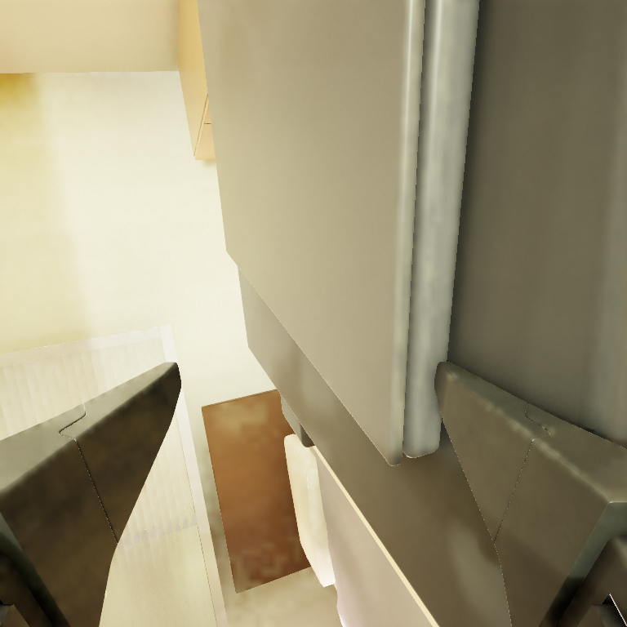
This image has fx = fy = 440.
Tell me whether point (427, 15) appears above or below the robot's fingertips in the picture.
Point (427, 15) appears above the robot's fingertips in the picture.

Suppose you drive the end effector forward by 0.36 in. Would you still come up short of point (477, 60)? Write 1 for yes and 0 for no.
1

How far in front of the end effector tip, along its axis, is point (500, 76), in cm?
Estimated 1.0 cm.

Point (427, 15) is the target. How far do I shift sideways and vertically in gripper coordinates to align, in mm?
It's 30 mm right and 99 mm up in the gripper's frame.

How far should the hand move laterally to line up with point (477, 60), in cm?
Estimate: 4.5 cm right.

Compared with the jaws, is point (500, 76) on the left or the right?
Hmm, right.

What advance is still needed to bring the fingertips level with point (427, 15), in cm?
1.7 cm more.

